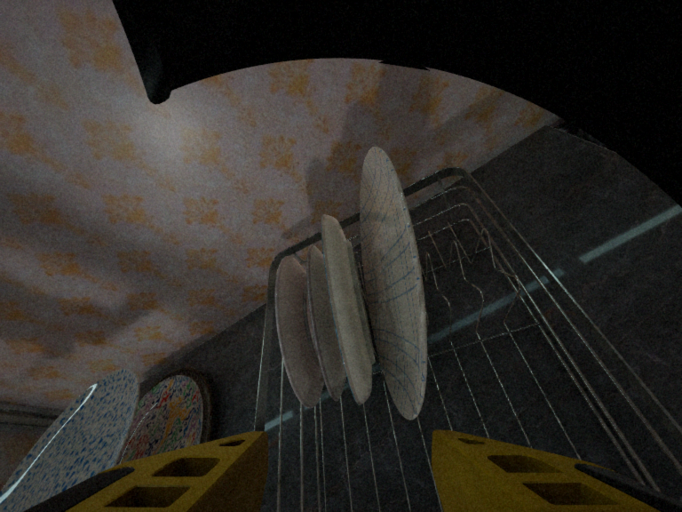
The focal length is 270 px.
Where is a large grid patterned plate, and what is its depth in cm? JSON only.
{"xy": [388, 204], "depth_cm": 24.7}
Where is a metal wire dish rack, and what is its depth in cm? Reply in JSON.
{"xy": [419, 185], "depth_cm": 36.0}
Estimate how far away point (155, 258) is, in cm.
43.1
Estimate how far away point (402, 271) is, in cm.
22.4
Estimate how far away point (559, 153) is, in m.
0.402
